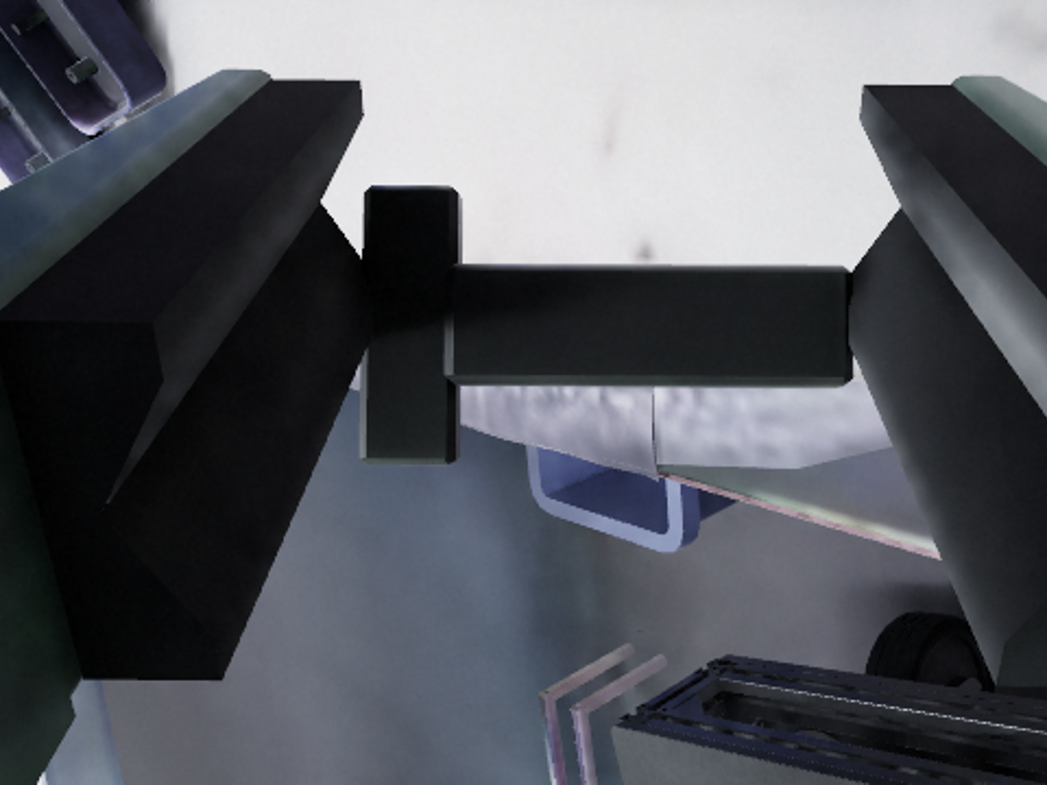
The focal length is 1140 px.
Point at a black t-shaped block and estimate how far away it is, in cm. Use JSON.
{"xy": [417, 258], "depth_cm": 10.1}
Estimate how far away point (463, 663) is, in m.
1.717
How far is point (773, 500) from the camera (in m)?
0.279
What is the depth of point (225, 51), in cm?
41.0
